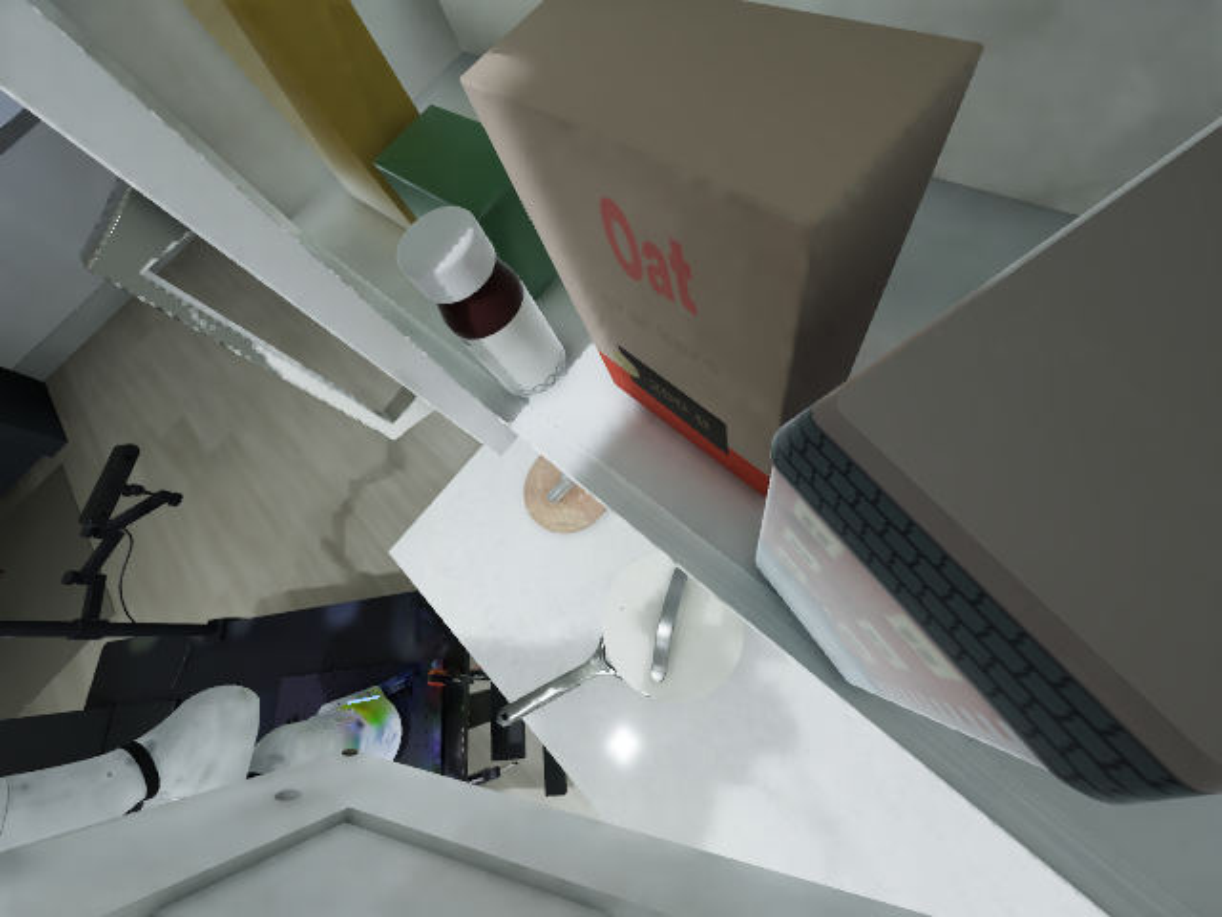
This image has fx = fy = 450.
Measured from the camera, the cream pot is 646 mm away.
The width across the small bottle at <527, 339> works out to 45 mm.
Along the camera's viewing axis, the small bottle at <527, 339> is 257 mm out.
